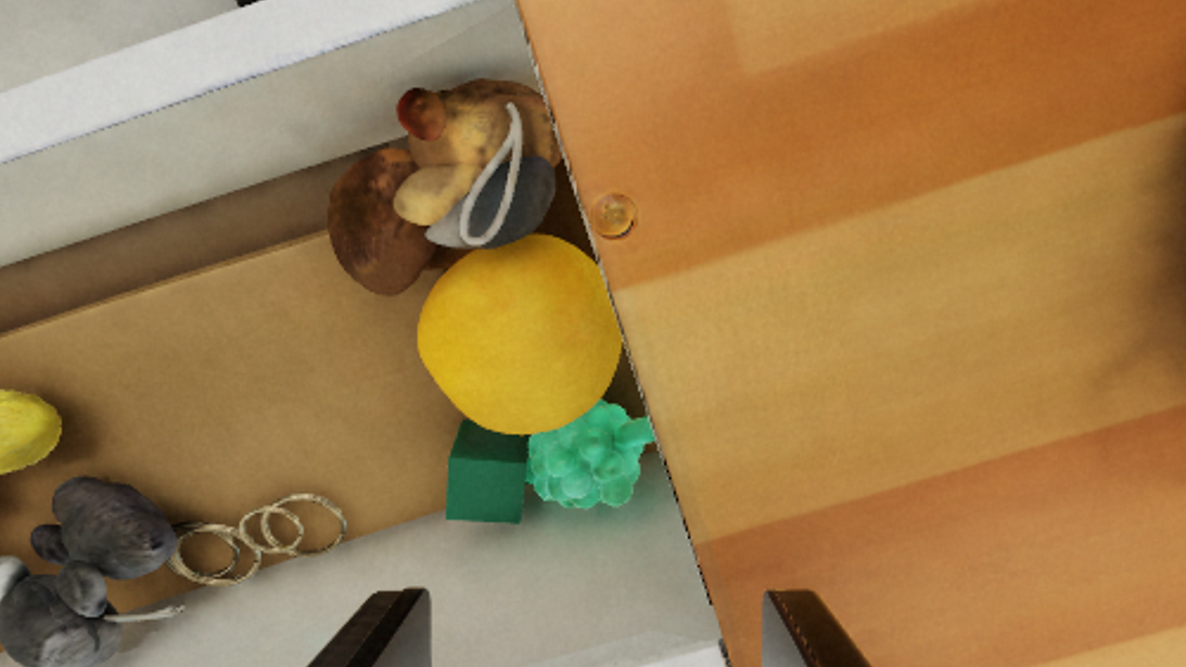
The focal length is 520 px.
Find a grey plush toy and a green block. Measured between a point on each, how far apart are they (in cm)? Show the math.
Grey plush toy: pixel (58, 608), depth ≈ 19.0 cm
Green block: pixel (477, 454), depth ≈ 19.8 cm
Difference across the image ≈ 16.0 cm
Depth difference = 19.8 - 19.0 = 0.8 cm
Straight-line distance = √(difference across the image² + depth difference²) = √(16.0² + 0.8²) = 16.0 cm
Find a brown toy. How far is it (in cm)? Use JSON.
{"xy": [489, 172], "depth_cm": 13.6}
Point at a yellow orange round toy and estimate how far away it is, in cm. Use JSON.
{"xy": [513, 361], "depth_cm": 14.2}
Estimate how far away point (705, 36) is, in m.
0.094
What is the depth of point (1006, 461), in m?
0.115
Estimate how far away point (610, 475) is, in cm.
18.1
